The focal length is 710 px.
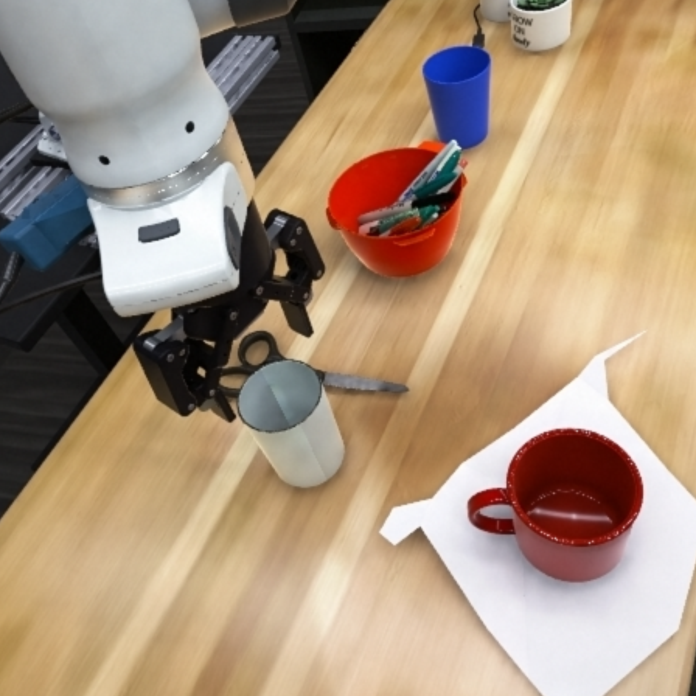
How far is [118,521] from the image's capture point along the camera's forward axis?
635mm

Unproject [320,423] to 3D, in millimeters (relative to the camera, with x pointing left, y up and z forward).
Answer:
(21, -59, 559)

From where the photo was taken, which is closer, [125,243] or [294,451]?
[125,243]

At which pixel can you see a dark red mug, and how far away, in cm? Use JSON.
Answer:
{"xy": [594, 499], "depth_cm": 54.7}

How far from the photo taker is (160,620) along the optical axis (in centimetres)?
56.9

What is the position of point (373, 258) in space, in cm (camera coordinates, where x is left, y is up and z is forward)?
(-2.6, 9.0, 71.1)

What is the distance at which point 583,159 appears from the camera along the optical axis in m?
0.803

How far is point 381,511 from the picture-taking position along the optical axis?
587 millimetres

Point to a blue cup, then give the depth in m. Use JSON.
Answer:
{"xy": [452, 69], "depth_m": 0.843}

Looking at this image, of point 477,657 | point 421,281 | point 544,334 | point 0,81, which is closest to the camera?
point 477,657

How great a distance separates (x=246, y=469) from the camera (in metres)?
0.640

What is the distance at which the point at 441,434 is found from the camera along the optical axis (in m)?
0.621

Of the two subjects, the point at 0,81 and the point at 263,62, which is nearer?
the point at 263,62

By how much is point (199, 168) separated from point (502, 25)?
2.673 ft

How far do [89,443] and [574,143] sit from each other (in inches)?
24.68

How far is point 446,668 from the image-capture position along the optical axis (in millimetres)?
502

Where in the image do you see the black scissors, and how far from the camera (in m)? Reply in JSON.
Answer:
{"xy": [229, 370], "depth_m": 0.704}

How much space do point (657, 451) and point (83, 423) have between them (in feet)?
1.760

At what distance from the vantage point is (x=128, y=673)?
21.56 inches

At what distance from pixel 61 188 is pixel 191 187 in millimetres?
136
